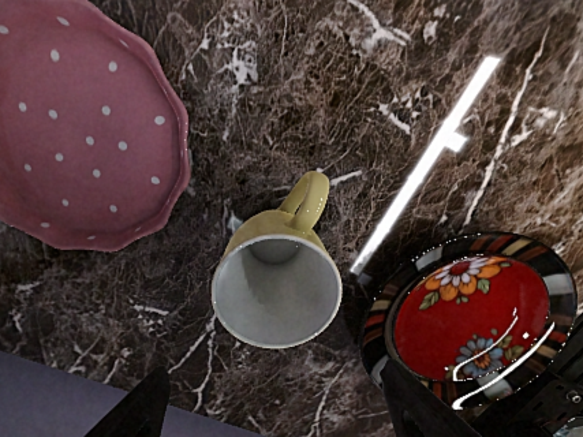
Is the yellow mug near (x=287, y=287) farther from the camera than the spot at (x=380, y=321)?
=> no
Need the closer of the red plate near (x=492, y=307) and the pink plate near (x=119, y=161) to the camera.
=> the pink plate
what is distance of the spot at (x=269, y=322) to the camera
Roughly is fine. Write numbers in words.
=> seventeen centimetres
